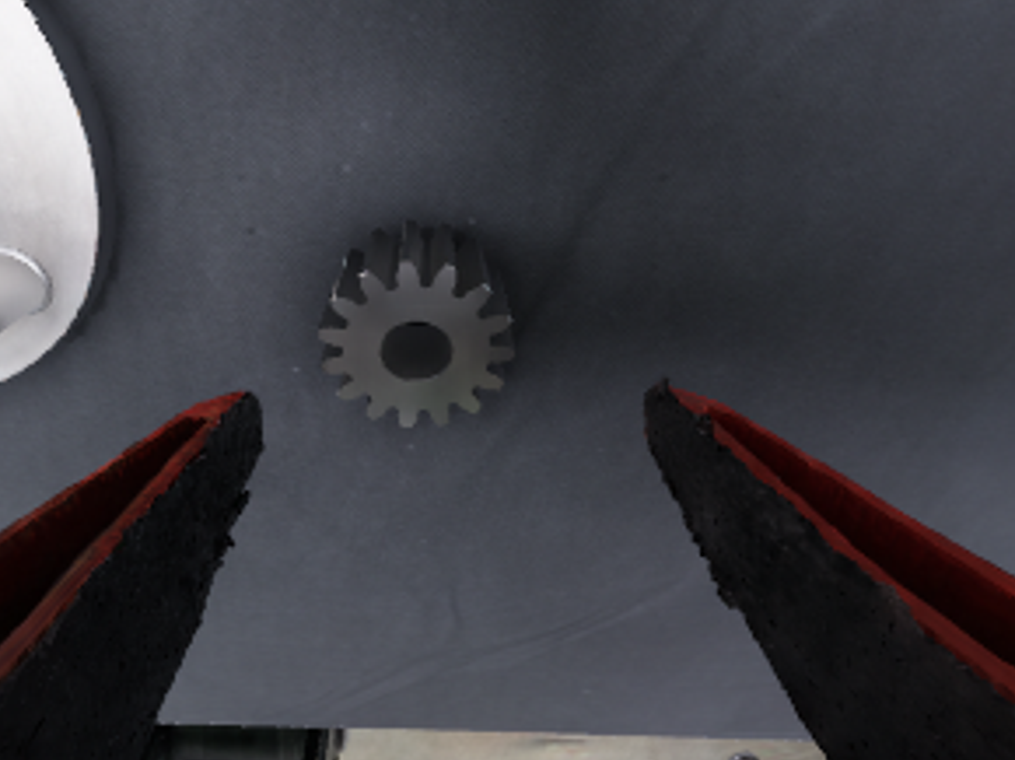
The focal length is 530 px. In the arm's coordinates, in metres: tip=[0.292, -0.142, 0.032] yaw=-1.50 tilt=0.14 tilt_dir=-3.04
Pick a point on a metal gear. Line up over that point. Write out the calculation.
Metal gear: pixel (467, 358)
Going straight down, the gripper lands at: (444, 296)
Error right in the image ~ 0.004 m
Error up in the image ~ -0.002 m
Image right, in the arm's axes = (cos(yaw), sin(yaw)) = (cos(-1.50), sin(-1.50)) = (0.071, -0.997)
Image up, in the arm's axes = (-sin(yaw), cos(yaw)) = (0.997, 0.071)
Move = error right * image right + error up * image up = 0.004 * (0.071, -0.997) + (-0.002) * (0.997, 0.071) = (-0.002, -0.004) m
Target = tip + move = (0.292, -0.142) + (-0.002, -0.004) = (0.290, -0.146) m
Distance to move = sqrt((-0.002)**2 + (-0.004)**2) = 0.004 m
Lined up already (within 0.02 m)? 0.004 < 0.02, so yes
